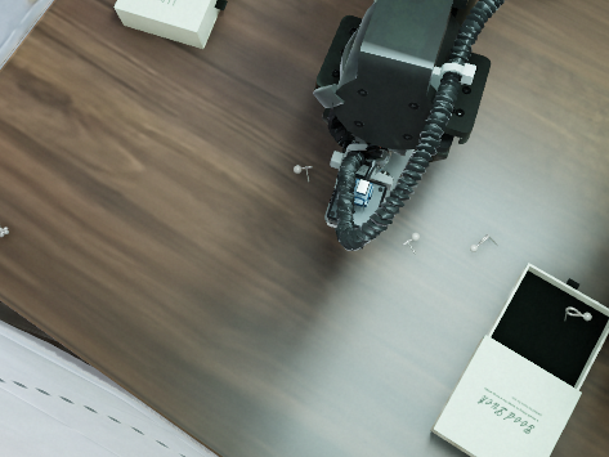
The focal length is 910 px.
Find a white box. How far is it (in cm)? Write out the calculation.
Position in the image: (520, 345)
Opposite edges: (476, 345), (577, 401)
Size in the image = √((577 − 476)² + (401 − 345)²) = 115 px
Actual size ≈ 8.0 cm
Depth = focal length × actual size / size in the image = 910 × 8.0 / 115 = 63.3 cm
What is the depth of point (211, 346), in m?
0.709
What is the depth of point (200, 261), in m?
0.733
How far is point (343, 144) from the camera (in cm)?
52.2
